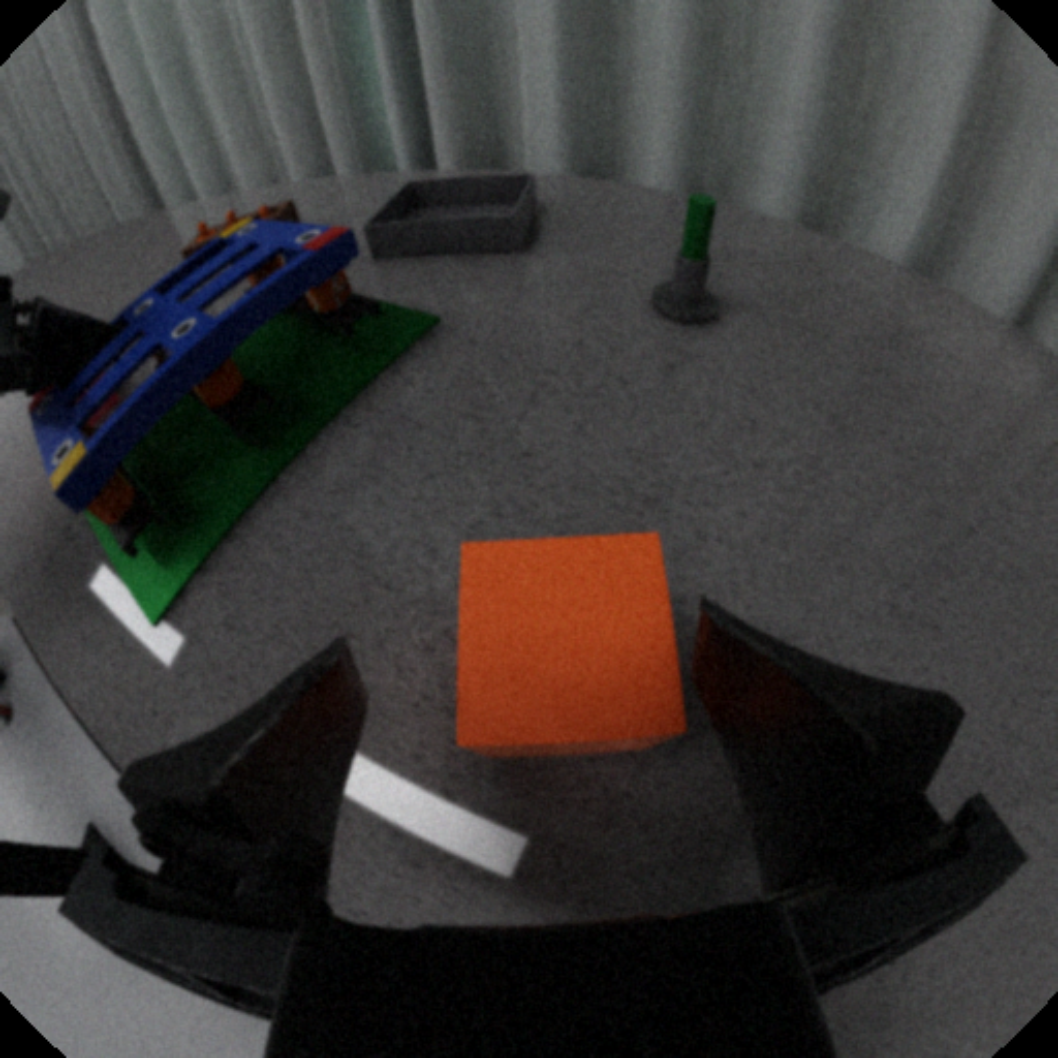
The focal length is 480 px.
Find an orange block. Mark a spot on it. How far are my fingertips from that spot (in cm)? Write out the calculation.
Where the fingertips would meet: at (529, 645), depth ≈ 12.1 cm
Orange block: at (579, 658), depth ≈ 12.2 cm
Ahead = object depth − fingertip depth = 12.2 − 12.1 = 0.1 cm
Right of the fingertips ≈ 1.3 cm
Down from the fingertips ≈ 0.4 cm
Straight-line distance = √(ahead² + right² + down²) = √(0.1² + 1.3² + 0.4²) = 1.4 cm
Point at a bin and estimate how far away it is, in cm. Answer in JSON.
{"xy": [486, 209], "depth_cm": 37.7}
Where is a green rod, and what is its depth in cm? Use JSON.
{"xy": [699, 224], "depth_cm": 22.9}
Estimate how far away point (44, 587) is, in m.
0.211
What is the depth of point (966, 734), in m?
0.144
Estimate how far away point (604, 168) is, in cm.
44.7
